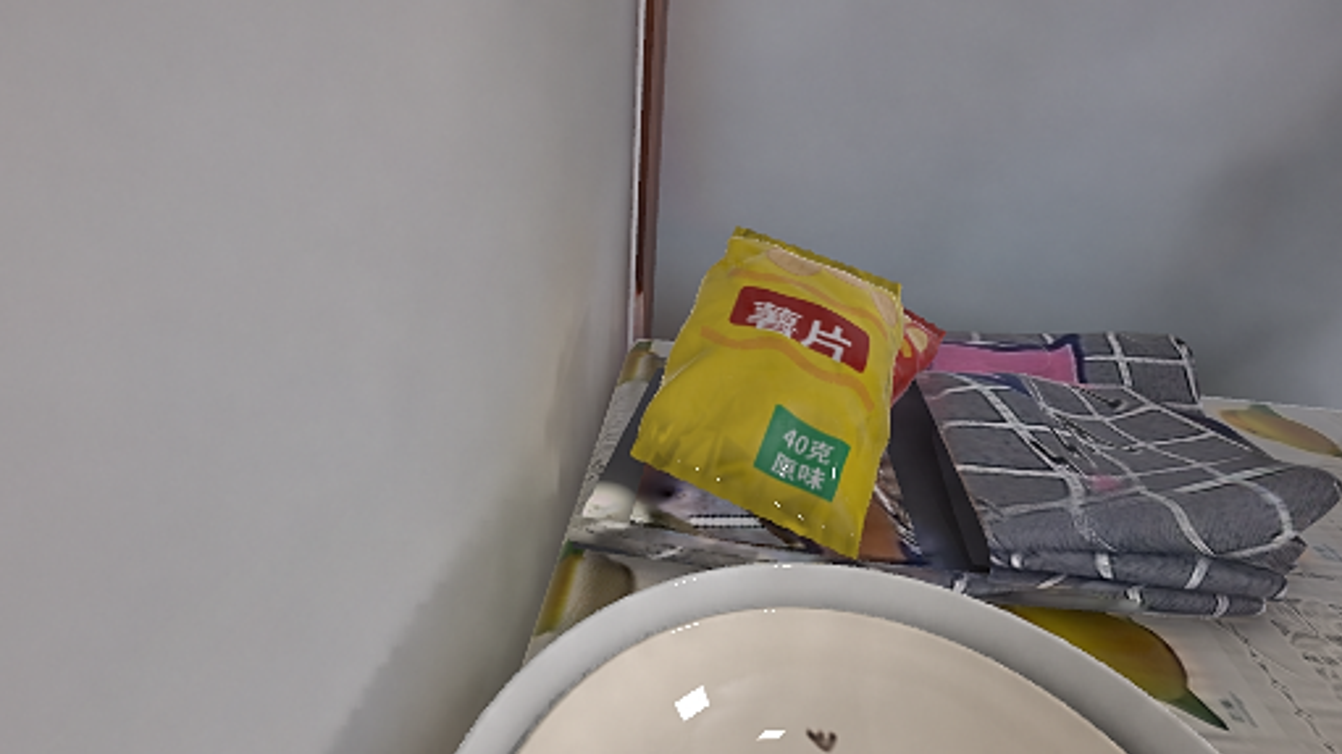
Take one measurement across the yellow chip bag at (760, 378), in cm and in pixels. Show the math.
Actual size ≈ 11.2 cm
Edge pixels: (672, 346), (889, 425)
Apparent size = sqrt((889 - 672)^2 + (425 - 346)^2) = 231 px
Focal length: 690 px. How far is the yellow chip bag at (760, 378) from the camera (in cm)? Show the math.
Depth = focal length * actual size / apparent size = 690 * 11.2 / 231 = 33.5 cm
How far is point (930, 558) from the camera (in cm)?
35.1
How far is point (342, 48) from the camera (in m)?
0.145
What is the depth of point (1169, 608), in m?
0.324
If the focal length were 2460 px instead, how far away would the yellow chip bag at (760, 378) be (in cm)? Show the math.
Depth = focal length * actual size / apparent size = 2460 * 11.2 / 231 = 119.3 cm
